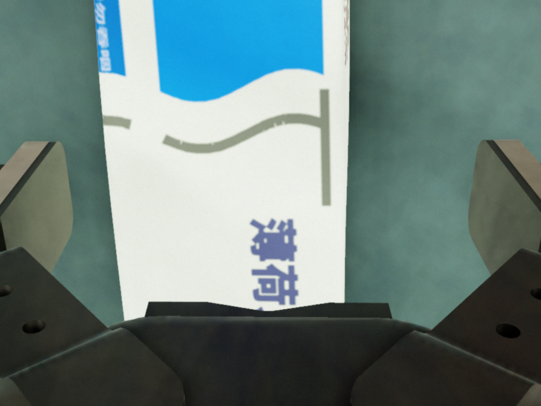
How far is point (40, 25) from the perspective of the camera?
19.6 cm

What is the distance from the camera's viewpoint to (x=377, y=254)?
229 millimetres

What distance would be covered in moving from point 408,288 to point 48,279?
0.170m

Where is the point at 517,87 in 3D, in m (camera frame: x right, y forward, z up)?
(0.071, 0.204, 0.033)

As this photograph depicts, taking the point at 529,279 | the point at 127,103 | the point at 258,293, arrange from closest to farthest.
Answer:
the point at 529,279 → the point at 127,103 → the point at 258,293

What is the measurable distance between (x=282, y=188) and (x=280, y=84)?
0.090 ft

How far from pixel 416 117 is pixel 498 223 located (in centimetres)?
8.1

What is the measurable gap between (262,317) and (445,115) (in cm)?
13.8

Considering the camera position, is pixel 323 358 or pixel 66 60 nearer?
pixel 323 358

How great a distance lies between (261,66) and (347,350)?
9.8 centimetres

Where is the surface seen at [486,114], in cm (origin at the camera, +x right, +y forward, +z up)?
(6.3, 20.8, 2.6)

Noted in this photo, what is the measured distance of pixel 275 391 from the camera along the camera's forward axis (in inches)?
2.92

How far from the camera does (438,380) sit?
2.49 inches

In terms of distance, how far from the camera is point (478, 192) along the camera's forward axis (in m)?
0.145

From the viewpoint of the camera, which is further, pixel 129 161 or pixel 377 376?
pixel 129 161

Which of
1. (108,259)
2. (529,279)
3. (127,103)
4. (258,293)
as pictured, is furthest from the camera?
(108,259)

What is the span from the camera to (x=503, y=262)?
0.129 metres

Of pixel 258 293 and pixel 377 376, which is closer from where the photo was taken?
pixel 377 376

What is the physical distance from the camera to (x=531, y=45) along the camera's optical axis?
199mm

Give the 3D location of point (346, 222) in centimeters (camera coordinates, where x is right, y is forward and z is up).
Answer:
(2.4, 22.4, -0.6)

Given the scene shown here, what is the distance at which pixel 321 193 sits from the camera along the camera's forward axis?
0.179 m

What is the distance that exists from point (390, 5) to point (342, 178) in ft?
0.173

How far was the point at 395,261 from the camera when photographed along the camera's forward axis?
0.755ft
